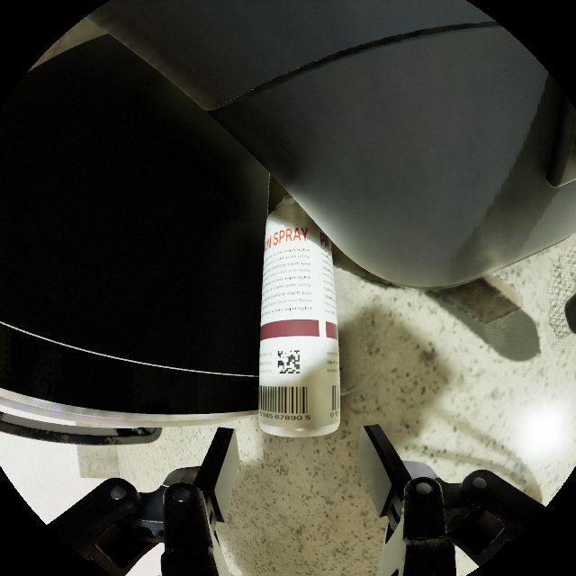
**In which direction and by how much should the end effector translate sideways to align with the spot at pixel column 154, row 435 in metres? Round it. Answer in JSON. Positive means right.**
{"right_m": -0.13}

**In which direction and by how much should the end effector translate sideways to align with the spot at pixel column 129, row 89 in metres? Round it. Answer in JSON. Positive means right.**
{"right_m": -0.13}

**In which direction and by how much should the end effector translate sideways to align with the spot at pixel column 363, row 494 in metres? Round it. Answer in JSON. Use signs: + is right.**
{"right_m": 0.05}

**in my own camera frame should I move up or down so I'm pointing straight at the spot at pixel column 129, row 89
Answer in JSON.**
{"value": "up"}

